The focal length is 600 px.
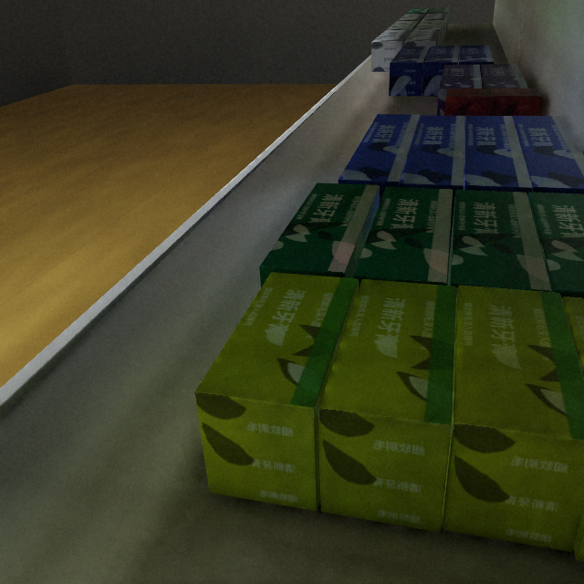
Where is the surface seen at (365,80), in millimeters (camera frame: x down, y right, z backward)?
(-306, 107, -866)

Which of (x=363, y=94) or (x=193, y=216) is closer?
(x=193, y=216)

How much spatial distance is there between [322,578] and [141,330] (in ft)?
0.500

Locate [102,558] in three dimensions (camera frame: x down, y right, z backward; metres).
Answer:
(0.075, -0.054, -0.169)

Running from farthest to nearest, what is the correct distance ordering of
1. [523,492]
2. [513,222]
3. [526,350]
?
1. [513,222]
2. [526,350]
3. [523,492]

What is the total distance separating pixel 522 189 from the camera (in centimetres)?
31.0

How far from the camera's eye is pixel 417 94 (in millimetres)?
744

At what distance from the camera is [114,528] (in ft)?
0.584

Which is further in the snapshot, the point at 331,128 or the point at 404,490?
the point at 331,128

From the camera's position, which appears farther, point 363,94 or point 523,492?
point 363,94

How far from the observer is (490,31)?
4.604 feet

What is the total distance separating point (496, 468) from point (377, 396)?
36mm

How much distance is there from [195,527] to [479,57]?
28.17 inches

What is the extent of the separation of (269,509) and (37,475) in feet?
0.261

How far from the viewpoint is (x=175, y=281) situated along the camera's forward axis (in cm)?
32.1

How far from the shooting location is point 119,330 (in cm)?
27.8

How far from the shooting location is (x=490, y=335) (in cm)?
18.8

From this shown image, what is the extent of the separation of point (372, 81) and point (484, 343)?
74.6 cm

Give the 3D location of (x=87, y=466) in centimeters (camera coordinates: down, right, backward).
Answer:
(5.9, -6.9, -20.1)

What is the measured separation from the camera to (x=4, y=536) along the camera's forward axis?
177 mm

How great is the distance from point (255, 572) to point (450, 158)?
0.274m

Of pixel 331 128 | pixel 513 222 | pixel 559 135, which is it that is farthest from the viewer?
pixel 331 128

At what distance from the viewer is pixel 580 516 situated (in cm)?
15.7
